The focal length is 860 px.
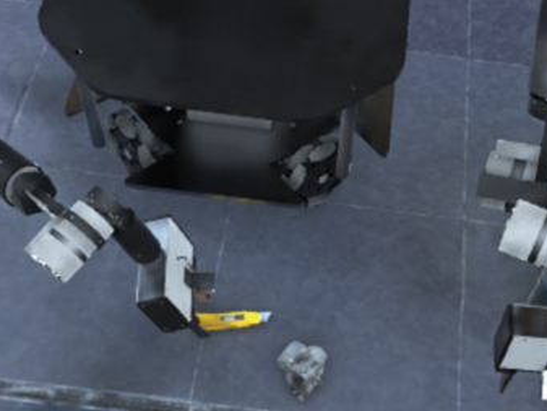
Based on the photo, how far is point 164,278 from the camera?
1.179 meters

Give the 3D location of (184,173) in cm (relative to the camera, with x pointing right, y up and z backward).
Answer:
(-13.5, 4.7, -136.2)

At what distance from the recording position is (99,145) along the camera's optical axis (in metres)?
1.384

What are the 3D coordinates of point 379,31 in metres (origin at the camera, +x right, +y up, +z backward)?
(0.156, 0.251, -1.287)

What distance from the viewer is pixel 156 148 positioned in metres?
1.405

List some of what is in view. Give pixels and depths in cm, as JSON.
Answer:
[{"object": "grey metal carburetor", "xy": [297, 371], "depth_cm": 125.3}]

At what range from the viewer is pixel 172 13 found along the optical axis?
1.298m

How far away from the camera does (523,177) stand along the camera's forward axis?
1.141 meters

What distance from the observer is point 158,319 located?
1.198 meters

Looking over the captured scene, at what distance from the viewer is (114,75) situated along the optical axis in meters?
1.220

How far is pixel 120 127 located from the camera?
4.607 feet

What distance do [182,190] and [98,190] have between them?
10.38 inches
